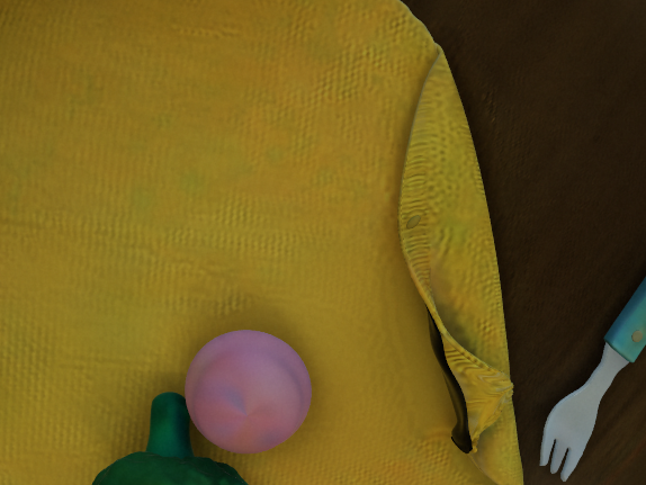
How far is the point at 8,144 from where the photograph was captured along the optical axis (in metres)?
0.233

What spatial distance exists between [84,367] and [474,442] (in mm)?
143

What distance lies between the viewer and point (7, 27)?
225 mm

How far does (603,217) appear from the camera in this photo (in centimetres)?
24.7

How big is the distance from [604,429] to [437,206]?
116mm

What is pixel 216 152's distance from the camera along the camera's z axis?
23.6 cm

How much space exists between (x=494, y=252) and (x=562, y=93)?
2.47 inches

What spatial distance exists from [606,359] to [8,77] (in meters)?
0.244

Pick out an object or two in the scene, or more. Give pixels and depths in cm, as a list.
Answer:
- pink ball [223, 394]: 21.0 cm

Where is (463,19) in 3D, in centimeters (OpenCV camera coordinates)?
(5.1, -7.7, 23.6)

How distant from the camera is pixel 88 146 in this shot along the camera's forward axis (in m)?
0.234

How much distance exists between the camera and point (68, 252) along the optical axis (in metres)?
0.239

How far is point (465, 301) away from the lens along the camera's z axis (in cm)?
23.9

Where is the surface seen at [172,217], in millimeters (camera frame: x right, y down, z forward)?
(-52, -9, 238)

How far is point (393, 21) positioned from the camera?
232 millimetres
